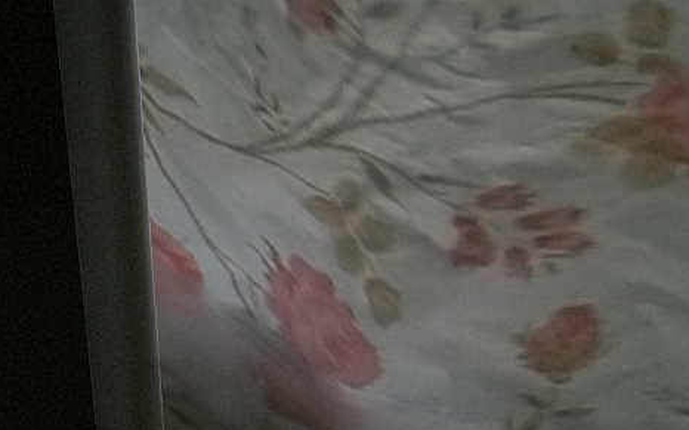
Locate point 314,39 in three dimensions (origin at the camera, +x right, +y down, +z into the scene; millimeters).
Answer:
(-10, -61, 1190)

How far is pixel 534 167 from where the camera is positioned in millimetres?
1210

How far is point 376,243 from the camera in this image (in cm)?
126.2

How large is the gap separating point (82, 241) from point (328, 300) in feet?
0.851

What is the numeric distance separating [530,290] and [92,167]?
11.61 inches

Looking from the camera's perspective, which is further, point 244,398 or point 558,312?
point 244,398

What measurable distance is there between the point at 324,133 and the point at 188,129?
0.263 ft

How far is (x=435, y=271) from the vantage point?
4.134 feet

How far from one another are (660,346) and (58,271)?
0.242 meters

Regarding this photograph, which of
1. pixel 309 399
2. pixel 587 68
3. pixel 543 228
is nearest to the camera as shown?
pixel 587 68

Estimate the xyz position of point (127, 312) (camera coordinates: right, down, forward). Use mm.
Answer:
(-68, 31, 1086)

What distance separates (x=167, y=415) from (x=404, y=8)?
0.352 metres

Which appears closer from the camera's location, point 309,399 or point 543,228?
point 543,228

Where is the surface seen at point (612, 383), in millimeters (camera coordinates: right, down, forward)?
(104, 65, 1328)

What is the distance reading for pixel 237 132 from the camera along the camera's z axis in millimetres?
1269

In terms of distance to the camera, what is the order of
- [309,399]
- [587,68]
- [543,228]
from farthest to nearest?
[309,399] > [543,228] > [587,68]

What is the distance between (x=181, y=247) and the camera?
1.352 m

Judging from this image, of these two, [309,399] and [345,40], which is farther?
[309,399]

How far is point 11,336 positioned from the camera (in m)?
1.272

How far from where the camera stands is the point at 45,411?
51.32 inches

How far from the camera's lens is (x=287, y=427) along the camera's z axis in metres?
1.395

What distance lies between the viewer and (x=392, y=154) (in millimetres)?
1219

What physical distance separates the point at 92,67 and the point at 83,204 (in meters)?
0.074
